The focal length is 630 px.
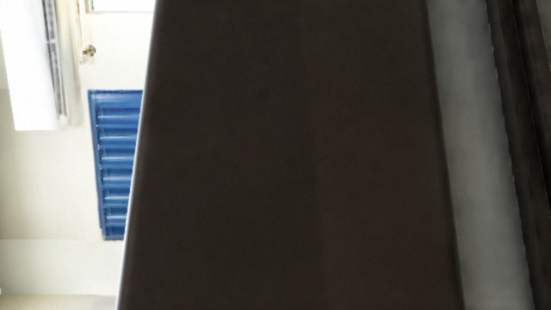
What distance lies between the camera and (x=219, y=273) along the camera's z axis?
8.2 centimetres

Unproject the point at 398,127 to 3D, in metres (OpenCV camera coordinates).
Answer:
(0.018, -0.004, 0.092)

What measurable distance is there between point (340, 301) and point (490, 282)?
4.3cm

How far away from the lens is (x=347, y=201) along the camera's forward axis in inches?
3.42

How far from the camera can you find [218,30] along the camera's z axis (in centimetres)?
10.0

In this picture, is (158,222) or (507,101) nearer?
(158,222)

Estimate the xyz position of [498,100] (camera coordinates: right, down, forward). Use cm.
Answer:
(4.5, -1.1, 12.7)

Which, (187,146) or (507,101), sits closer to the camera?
(187,146)

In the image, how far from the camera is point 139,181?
0.291ft

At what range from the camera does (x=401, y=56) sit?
9.8 centimetres

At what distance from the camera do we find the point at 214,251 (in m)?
0.084

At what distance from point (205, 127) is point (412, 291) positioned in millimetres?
37

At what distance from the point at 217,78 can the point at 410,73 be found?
29mm

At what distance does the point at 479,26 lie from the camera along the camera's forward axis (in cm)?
13.5

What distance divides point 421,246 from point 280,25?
0.136 feet

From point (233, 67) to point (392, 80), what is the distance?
0.080 feet

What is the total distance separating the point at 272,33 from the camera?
100 millimetres

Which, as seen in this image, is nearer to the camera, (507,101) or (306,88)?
(306,88)

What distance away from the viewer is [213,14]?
0.102 metres

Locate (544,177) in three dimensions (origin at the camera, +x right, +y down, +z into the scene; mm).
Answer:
(49, 4, 114)
